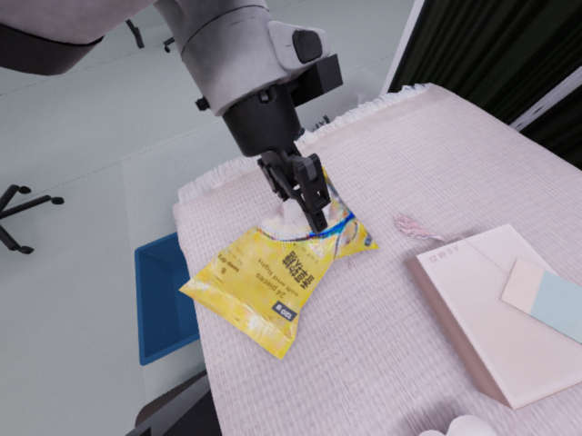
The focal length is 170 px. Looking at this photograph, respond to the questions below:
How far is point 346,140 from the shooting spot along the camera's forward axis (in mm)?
410

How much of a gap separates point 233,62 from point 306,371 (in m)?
0.350

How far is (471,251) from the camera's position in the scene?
0.812 feet

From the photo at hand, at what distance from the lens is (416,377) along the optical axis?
0.226m

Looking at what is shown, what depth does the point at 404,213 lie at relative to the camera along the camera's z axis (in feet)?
1.058

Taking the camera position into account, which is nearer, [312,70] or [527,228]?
[312,70]

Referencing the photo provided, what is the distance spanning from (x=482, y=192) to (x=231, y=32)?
1.510 ft

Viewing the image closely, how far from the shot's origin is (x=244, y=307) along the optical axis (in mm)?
240

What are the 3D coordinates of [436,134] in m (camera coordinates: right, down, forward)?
(0.330, -0.189, 0.397)

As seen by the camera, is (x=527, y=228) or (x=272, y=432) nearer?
(x=272, y=432)

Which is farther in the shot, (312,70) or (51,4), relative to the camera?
(312,70)

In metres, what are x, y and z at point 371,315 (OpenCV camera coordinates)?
(0.119, 0.145, 0.259)

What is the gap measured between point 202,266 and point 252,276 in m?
0.126

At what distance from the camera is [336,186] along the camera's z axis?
0.358 meters

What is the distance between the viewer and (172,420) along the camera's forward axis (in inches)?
10.48

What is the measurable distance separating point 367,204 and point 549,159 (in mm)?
379

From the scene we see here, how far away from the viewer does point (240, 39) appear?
0.426 feet

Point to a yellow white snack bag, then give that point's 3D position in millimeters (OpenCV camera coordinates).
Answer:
(285,264), at (-7, 65, 242)
